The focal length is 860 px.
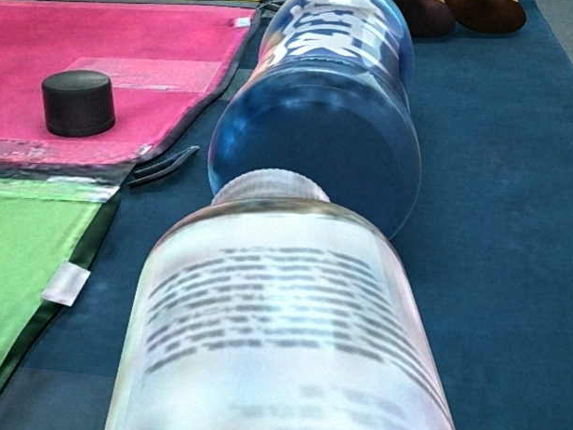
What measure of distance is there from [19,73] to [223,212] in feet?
1.08

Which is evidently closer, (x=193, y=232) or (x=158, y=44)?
(x=193, y=232)

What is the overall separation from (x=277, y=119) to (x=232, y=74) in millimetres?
218

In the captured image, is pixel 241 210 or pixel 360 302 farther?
pixel 241 210

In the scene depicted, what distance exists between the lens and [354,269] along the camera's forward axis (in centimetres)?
17.4

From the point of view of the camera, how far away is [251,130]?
270 millimetres

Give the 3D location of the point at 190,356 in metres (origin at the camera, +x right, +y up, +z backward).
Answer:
(-0.017, -0.025, -0.148)

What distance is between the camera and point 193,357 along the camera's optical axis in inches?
5.81

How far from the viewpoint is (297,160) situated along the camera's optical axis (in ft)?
0.91

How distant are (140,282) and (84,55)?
350mm

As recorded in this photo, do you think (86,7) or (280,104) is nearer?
(280,104)

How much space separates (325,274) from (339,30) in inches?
6.82

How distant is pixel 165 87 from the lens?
1.513 ft

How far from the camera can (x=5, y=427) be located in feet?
0.75

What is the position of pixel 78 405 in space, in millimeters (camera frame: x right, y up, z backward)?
(-57, -53, -237)

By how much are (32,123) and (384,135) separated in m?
0.21

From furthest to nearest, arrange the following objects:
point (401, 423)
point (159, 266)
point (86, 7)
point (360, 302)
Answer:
point (86, 7)
point (159, 266)
point (360, 302)
point (401, 423)

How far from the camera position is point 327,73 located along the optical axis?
26.7cm

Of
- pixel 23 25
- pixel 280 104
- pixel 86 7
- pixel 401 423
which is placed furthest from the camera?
pixel 86 7

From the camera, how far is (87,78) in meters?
0.40

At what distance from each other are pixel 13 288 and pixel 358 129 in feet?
0.41

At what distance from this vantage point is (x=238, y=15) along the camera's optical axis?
59.3cm

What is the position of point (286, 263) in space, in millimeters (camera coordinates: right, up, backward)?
(0, -10, -173)
